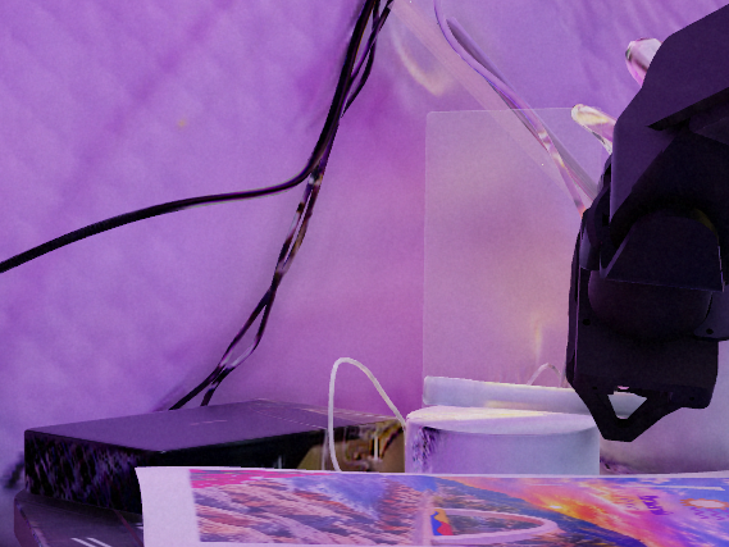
Looking through the camera, the white cylinder at <532, 397> is about 5.7ft away.
The estimated depth of the surface at <418, 472> from the camera is 5.7ft.
The surface at <245, 427> lies at roughly 5.8ft from the camera.
The segment joining the surface at <639, 132> and the white cylinder at <532, 397> has a length of 0.6ft.
